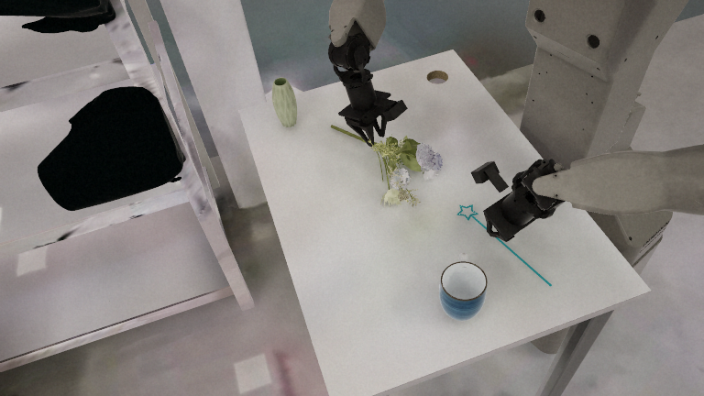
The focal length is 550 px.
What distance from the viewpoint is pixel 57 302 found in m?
1.803

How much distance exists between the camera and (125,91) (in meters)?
1.114

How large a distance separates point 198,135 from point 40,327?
0.825 metres

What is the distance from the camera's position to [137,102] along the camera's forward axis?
1.129 metres

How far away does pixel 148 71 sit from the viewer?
1.130 meters

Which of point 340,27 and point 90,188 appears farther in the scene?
point 90,188

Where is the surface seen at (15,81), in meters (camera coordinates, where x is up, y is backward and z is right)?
(0.233, -1.092, -0.671)

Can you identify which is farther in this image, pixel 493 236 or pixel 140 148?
pixel 140 148

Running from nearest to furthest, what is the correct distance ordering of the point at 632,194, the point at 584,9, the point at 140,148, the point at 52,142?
the point at 632,194 < the point at 584,9 < the point at 140,148 < the point at 52,142

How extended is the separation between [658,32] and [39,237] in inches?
58.65

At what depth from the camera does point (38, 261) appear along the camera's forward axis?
191.8 centimetres

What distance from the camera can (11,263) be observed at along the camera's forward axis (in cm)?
192.3

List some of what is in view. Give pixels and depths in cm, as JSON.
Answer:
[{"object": "pale green vase", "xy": [290, 109], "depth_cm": 129.2}, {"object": "artificial flower bouquet", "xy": [421, 157], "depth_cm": 114.2}, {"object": "blue mug", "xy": [462, 293], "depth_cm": 100.4}]

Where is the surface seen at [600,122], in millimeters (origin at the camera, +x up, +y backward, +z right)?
(162, -1174, 533)

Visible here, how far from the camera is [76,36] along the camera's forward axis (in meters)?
1.183

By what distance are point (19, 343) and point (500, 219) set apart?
1556 mm

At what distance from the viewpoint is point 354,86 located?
3.684 feet

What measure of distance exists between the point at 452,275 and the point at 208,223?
2.582ft
